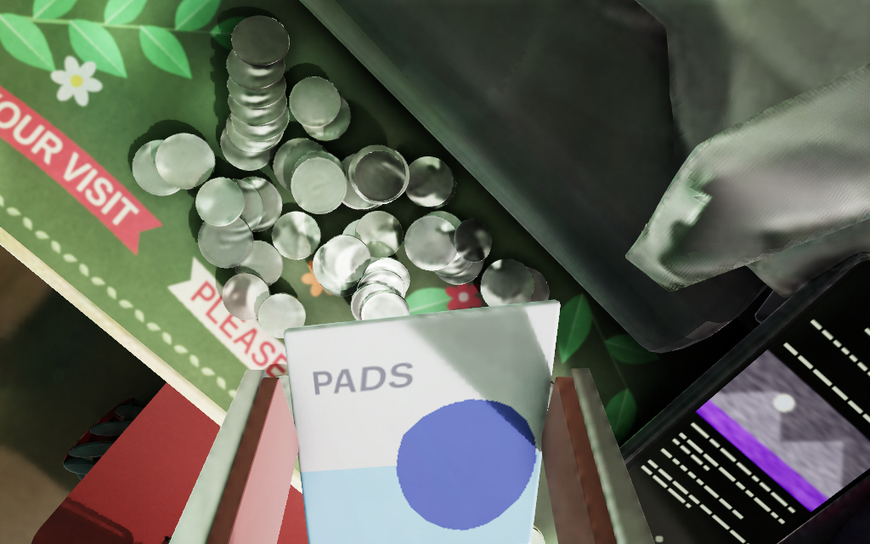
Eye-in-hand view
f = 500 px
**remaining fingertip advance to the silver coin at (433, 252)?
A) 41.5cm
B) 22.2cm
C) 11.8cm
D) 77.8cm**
C

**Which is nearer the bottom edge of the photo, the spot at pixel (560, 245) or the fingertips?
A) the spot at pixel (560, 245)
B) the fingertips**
B

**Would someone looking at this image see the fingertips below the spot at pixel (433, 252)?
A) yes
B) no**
A

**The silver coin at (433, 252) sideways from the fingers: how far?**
Right 0.3cm.

